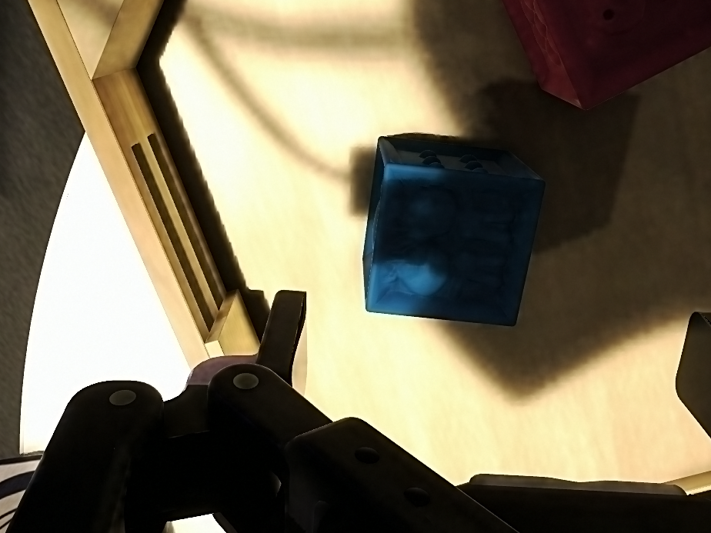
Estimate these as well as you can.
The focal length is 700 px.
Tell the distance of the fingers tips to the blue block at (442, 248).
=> about 0.071 metres
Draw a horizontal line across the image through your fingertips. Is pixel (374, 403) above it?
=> no
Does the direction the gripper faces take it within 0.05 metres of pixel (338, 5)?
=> no
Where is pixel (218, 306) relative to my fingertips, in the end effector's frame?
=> 0.089 metres left, 0.050 metres down, 0.108 metres forward
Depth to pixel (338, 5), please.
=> about 0.263 metres
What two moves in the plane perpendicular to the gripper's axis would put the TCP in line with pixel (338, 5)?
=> 0.039 metres left, 0.069 metres up
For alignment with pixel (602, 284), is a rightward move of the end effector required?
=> yes
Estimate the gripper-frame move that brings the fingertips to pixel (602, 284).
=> 0.074 metres right, 0.044 metres down, 0.119 metres forward
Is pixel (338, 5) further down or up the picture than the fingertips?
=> up
